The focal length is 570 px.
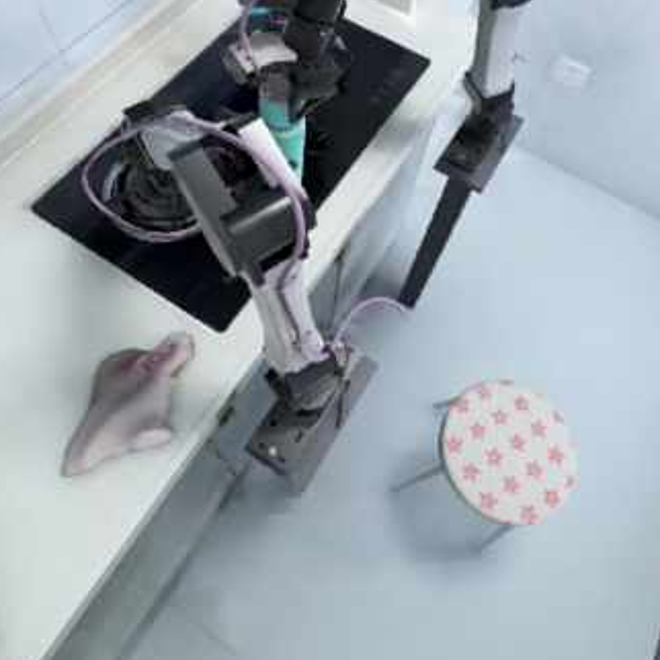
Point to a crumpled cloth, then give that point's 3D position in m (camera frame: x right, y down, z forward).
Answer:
[138, 378], at (-0.273, 0.048, 0.869)

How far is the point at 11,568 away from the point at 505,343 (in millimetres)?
1388

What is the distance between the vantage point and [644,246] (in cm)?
191.1

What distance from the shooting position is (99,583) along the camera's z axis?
2.704 feet

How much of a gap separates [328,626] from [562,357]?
983 millimetres

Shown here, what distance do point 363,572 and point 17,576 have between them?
946 millimetres

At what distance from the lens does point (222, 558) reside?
5.125 feet

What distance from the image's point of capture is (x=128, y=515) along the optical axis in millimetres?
831

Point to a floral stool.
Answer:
(497, 429)

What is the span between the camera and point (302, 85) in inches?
26.61

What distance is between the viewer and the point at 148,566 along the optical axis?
3.826 ft

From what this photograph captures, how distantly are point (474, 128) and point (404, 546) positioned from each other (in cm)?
109.0

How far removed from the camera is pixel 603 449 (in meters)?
1.69

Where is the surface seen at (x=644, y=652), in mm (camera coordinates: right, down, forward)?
(789, 748, 1540)

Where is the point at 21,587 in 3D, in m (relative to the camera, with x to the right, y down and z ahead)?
(-0.378, 0.296, 0.801)

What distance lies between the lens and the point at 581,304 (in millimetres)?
1829
